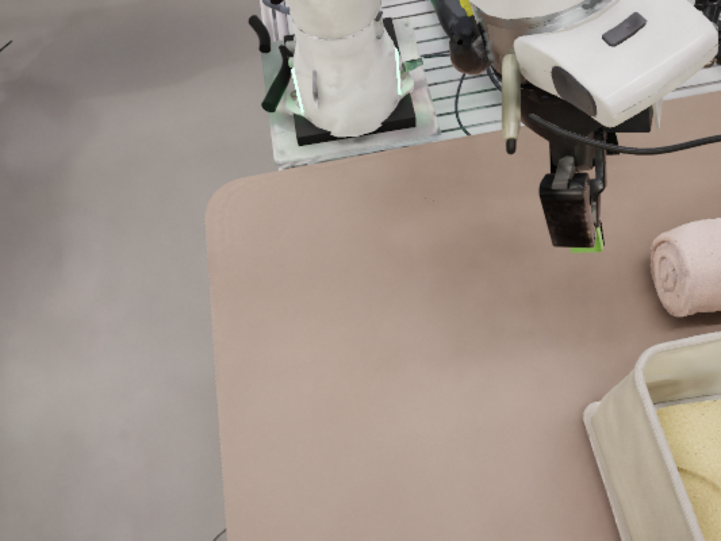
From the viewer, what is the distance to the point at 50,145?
1.961 meters

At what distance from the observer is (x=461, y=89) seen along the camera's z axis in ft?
3.143

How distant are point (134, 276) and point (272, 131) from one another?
0.951 m

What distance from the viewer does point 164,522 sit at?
142.3cm

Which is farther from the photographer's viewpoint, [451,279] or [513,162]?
[513,162]

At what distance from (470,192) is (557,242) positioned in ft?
0.898

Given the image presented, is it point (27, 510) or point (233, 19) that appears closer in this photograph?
point (27, 510)

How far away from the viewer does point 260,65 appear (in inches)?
80.45

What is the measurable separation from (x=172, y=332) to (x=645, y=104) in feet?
4.851

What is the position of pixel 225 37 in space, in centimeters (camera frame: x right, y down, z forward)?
(-44.9, -77.4, 211.6)

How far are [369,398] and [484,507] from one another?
0.139 meters

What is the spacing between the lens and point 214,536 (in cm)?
140.2

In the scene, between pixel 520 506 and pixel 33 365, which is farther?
pixel 33 365

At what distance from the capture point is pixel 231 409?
613 millimetres

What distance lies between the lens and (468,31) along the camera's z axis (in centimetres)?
96.9

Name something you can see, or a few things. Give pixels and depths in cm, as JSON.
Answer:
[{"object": "pink rolled towel", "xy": [710, 248], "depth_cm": 56.4}]

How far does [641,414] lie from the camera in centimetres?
45.7

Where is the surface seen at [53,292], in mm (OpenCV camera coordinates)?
(-832, 61, 1718)
